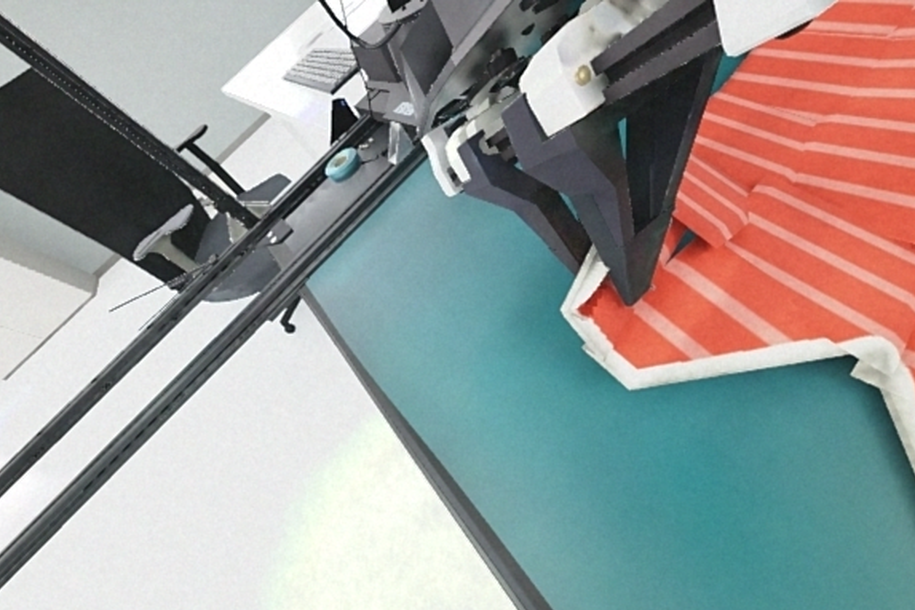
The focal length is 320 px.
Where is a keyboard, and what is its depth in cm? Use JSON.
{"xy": [313, 72], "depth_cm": 79.2}
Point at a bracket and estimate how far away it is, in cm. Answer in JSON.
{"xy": [398, 134], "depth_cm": 34.3}
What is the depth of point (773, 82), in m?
0.215
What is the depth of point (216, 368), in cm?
34.7
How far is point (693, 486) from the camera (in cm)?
14.5
